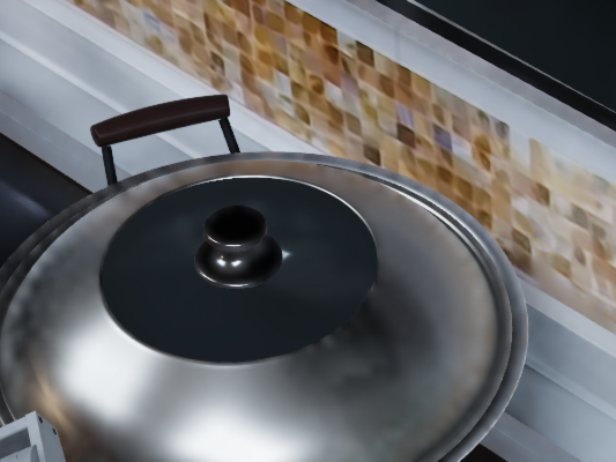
Prompt: Checking: how far is the surface at [112, 128] from my camera right now, in m? Round it.
Response: 2.2

Prompt: Is the separation between the surface at [600, 302] and the camera under 4.5 m?
Response: Yes.

Prompt: Going by depth from the camera, is the surface at [494, 151] the nearer one relative to the surface at [485, 27]?
Response: No.

Prompt: Depth estimate for the surface at [368, 326], please. Measure in m. Round it.
Response: 1.9

Prompt: Distance from the surface at [465, 64] to the surface at [277, 432], in m? Round it.
Response: 0.3

Prompt: Need depth of the surface at [465, 64] from the camera. Measure in m. Round it.
Response: 2.0

Prompt: Under 0.9 m from the camera, the surface at [277, 432]?
Response: No.

